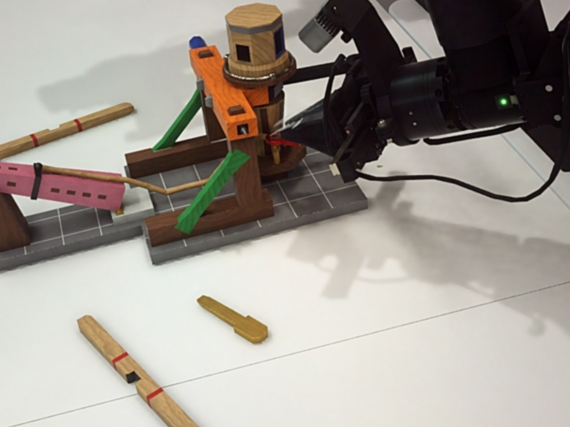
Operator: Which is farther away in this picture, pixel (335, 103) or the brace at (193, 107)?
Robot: the brace at (193, 107)
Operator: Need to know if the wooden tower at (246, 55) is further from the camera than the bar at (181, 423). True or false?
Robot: true
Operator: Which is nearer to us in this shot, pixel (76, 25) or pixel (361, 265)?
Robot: pixel (361, 265)
